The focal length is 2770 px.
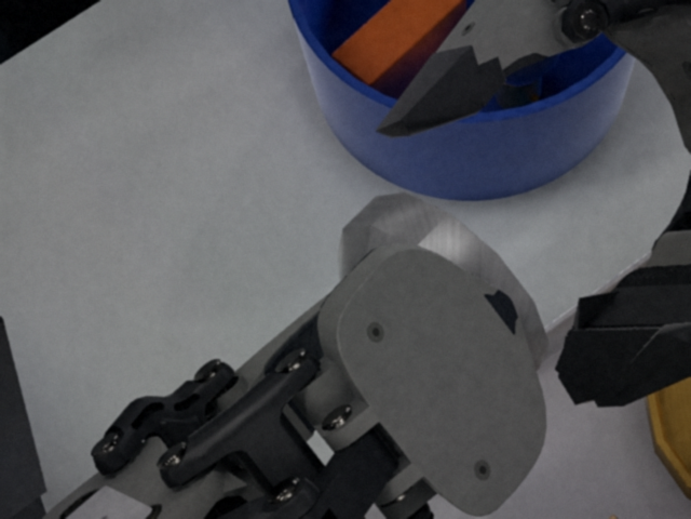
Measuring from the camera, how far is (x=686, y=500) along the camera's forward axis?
90.4 centimetres

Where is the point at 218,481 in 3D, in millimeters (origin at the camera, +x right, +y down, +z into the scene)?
(-27, 48, 599)

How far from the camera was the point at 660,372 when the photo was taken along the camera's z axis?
0.654 meters

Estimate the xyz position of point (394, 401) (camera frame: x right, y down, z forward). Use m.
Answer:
(0.011, 0.031, 0.598)

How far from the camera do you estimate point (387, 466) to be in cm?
59.8

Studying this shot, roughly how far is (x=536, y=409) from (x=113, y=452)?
0.319 feet

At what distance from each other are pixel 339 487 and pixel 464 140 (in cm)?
34.3

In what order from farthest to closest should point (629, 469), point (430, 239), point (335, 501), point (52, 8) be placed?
point (52, 8)
point (629, 469)
point (430, 239)
point (335, 501)

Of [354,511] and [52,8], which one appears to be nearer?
[354,511]

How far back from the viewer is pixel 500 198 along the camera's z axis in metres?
0.962

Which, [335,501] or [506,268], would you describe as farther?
[506,268]

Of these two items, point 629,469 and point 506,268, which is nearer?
point 506,268

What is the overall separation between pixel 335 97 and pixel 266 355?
27.7 centimetres

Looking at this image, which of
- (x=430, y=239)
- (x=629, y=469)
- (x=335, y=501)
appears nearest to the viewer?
(x=335, y=501)

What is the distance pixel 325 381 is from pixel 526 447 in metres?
0.050

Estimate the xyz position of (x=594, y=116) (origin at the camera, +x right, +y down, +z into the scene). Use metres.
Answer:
(0.084, -0.048, 0.937)

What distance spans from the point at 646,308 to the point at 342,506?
127 millimetres

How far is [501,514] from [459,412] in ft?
0.987

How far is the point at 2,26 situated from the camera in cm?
170.4

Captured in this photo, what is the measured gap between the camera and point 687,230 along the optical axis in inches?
27.40

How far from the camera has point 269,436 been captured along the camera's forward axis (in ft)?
1.959

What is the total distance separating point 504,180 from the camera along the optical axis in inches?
37.33

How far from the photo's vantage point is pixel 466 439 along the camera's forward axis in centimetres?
60.8
